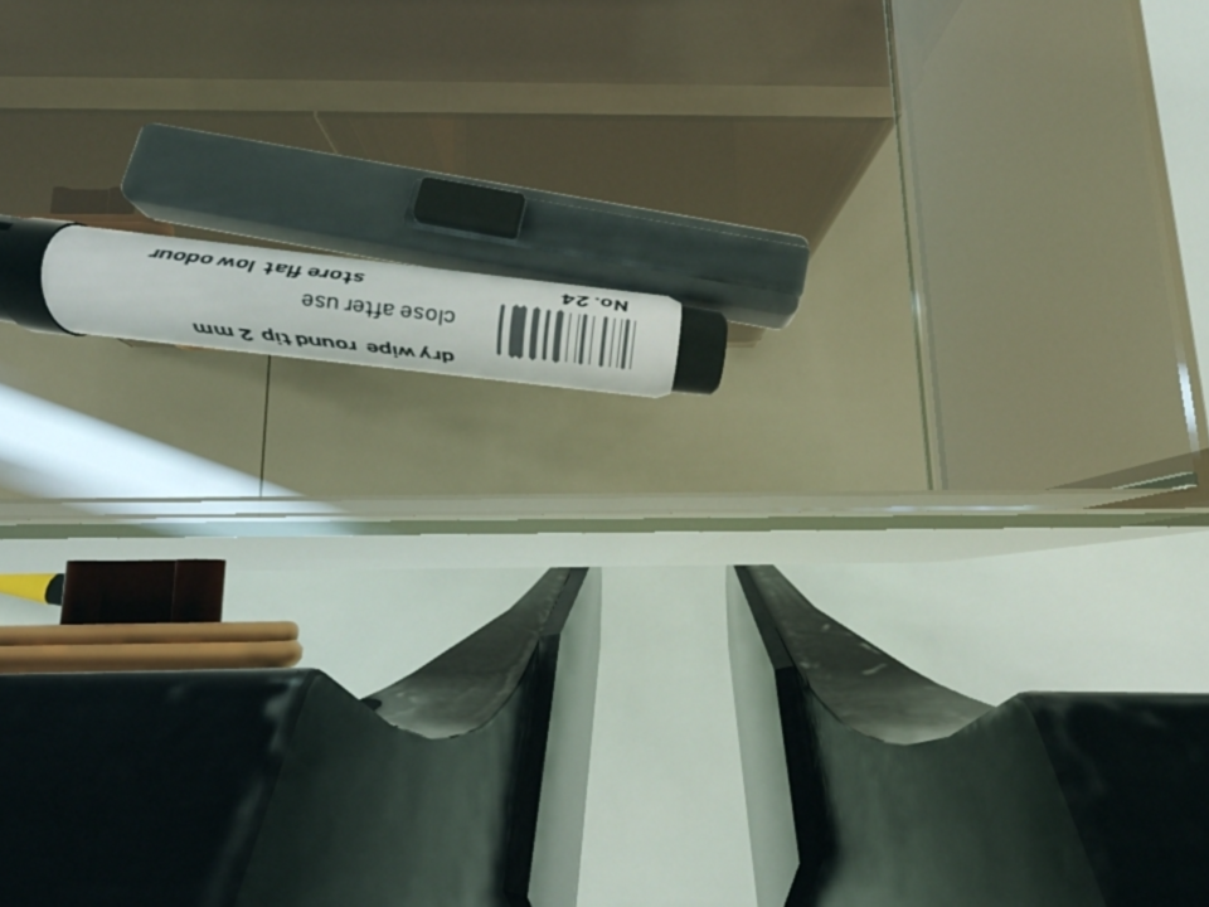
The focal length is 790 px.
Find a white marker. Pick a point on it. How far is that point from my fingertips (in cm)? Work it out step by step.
Where the fingertips would meet: at (659, 537), depth ≈ 14.3 cm
White marker: at (572, 339), depth ≈ 11.1 cm
Forward = object depth - fingertip depth = 11.1 - 14.3 = -3.2 cm
Right of the fingertips ≈ -1.3 cm
Down from the fingertips ≈ -3.1 cm
Straight-line distance = sqrt(forward^2 + right^2 + down^2) = sqrt((-3.2)^2 + (-1.3)^2 + (-3.1)^2) = 4.6 cm
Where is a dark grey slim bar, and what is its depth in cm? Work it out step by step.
Position in the image: (503, 231)
Edges: (128, 166), (804, 285)
Size in pixels = sqrt((804 - 128)^2 + (285 - 166)^2) = 686 px
Actual size ≈ 10.4 cm
Distance from the camera = focal length * actual size / size in pixels = 790 * 10.4 / 686 = 12.0 cm
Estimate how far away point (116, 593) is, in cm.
8.7
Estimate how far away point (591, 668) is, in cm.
13.2
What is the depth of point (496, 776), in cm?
7.3
